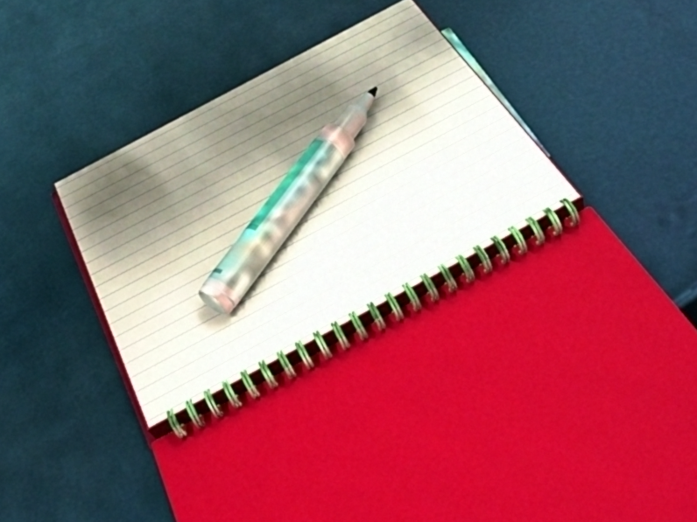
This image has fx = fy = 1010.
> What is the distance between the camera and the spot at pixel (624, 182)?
~0.437 meters
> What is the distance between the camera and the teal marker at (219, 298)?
~0.425 meters
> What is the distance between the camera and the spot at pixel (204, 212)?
~0.473 meters
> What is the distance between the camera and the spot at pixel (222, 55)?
~0.553 meters
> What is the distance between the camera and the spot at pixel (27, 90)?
~0.578 meters
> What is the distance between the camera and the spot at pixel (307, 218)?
~0.455 meters
